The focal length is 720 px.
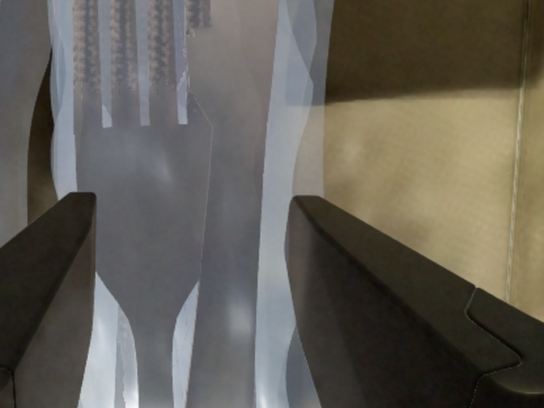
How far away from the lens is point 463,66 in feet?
0.473

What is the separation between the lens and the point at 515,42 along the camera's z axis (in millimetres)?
145

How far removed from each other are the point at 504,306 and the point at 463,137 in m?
0.072

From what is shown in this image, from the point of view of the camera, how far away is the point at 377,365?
8.4cm

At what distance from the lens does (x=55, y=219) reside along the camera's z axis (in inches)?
3.63

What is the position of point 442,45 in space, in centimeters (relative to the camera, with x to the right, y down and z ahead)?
(3.1, -3.0, 14.3)

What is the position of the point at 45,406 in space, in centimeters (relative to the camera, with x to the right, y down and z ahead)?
(-2.3, 2.1, 7.2)

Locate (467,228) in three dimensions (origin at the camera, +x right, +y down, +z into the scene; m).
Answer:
(0.036, 0.004, 0.149)

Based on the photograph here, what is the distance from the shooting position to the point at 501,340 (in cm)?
7.3

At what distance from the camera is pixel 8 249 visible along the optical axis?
8.1 centimetres

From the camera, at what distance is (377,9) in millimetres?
140

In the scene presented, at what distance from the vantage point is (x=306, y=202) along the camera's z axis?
10.8 cm

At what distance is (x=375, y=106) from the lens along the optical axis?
14.2 cm
